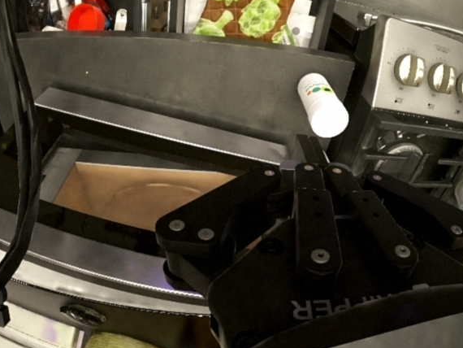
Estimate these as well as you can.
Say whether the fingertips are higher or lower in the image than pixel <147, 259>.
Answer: higher
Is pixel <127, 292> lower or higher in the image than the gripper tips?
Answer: lower
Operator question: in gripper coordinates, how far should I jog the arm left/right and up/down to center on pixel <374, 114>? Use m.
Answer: right 0.152 metres; down 0.059 metres
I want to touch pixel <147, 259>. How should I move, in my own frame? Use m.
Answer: left 0.133 metres; down 0.138 metres; forward 0.030 metres
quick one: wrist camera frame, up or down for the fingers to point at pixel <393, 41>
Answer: up
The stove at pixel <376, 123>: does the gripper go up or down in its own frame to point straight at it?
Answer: down
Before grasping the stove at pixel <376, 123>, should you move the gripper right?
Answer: yes
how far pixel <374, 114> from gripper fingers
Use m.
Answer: 0.292 metres
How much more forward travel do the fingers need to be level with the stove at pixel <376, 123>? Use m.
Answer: 0.231 metres
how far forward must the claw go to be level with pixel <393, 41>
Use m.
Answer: 0.249 metres
